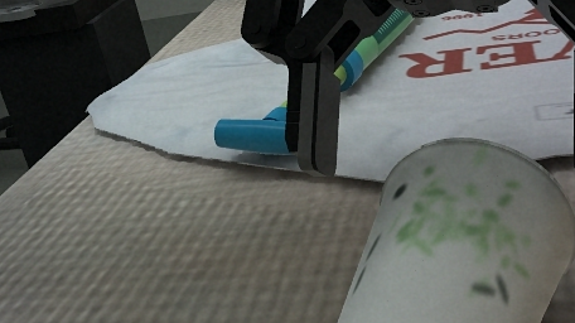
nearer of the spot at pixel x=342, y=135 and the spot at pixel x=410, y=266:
the spot at pixel x=410, y=266
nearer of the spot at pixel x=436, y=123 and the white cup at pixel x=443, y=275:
the white cup at pixel x=443, y=275
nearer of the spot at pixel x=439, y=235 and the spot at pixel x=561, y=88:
the spot at pixel x=439, y=235
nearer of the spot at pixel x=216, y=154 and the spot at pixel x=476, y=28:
the spot at pixel x=216, y=154
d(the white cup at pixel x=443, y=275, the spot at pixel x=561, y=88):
27 cm
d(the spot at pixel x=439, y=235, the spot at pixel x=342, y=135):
23 cm
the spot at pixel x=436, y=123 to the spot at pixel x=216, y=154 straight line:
13 cm
